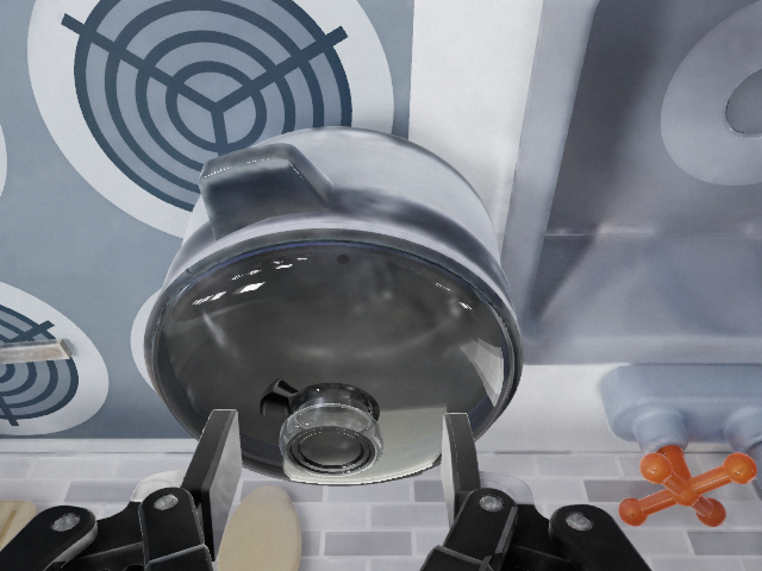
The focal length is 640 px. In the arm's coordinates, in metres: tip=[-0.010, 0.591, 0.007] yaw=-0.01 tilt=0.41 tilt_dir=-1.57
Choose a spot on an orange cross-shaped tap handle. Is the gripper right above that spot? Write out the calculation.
Orange cross-shaped tap handle: at (709, 509)
Where the gripper would land: (342, 409)
Offset right in the picture ≈ 0.153 m
Offset up in the picture ≈ -0.094 m
Picture right, in the arm's axes = (cos(yaw), sin(yaw)) = (cos(-0.01), sin(-0.01)) = (1.000, -0.010)
Picture up, in the arm's axes = (-sin(yaw), cos(yaw)) = (0.010, 1.000)
Move = offset right * picture right + offset up * picture up = 0.153 * (1.000, -0.010) + (-0.094) * (0.010, 1.000) = (0.152, -0.096) m
New position = tip + move = (-0.010, 0.591) + (0.152, -0.096) = (0.142, 0.495) m
Distance to move = sqrt(0.152^2 + (-0.096)^2) = 0.180 m
Lined up (within 0.02 m)? 0.180 >= 0.02, so no
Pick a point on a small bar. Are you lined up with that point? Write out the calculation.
Small bar: at (25, 351)
Where the gripper would land: (342, 409)
Offset right in the picture ≈ -0.147 m
Offset up in the picture ≈ -0.053 m, after correcting for the viewing angle (in raw pixels, the point is above the landing spot)
Picture right, in the arm's axes = (cos(yaw), sin(yaw)) = (cos(-0.01), sin(-0.01)) = (1.000, -0.010)
Picture up, in the arm's axes = (-sin(yaw), cos(yaw)) = (0.010, 1.000)
Move = offset right * picture right + offset up * picture up = -0.147 * (1.000, -0.010) + (-0.053) * (0.010, 1.000) = (-0.148, -0.052) m
New position = tip + move = (-0.010, 0.591) + (-0.148, -0.052) = (-0.158, 0.539) m
Distance to move = sqrt((-0.148)^2 + (-0.052)^2) = 0.157 m
Lined up (within 0.02 m)? 0.157 >= 0.02, so no
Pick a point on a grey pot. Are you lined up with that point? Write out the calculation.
Grey pot: at (366, 157)
Where the gripper would land: (342, 409)
Offset right in the picture ≈ 0.008 m
Offset up in the picture ≈ 0.057 m
Picture right, in the arm's axes = (cos(yaw), sin(yaw)) = (cos(-0.01), sin(-0.01)) = (1.000, -0.010)
Picture up, in the arm's axes = (-sin(yaw), cos(yaw)) = (0.010, 1.000)
Move = offset right * picture right + offset up * picture up = 0.008 * (1.000, -0.010) + 0.057 * (0.010, 1.000) = (0.009, 0.057) m
New position = tip + move = (-0.010, 0.591) + (0.009, 0.057) = (-0.001, 0.648) m
Distance to move = sqrt(0.009^2 + 0.057^2) = 0.058 m
Lined up (within 0.02 m)? 0.058 >= 0.02, so no
